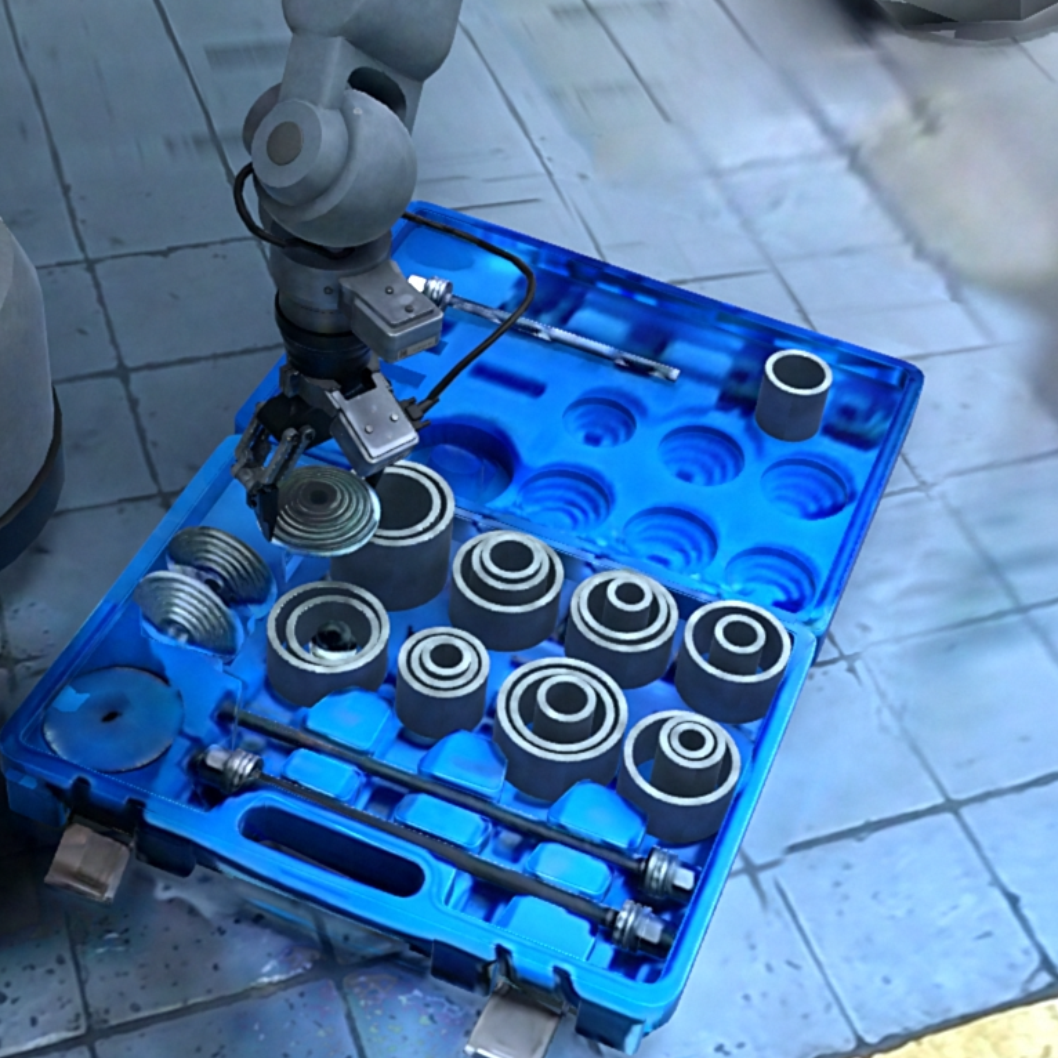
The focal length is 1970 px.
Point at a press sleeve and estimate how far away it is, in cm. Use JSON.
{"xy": [279, 667], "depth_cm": 137.1}
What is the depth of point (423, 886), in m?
1.25
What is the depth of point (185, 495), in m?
1.48
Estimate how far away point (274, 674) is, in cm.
138.4
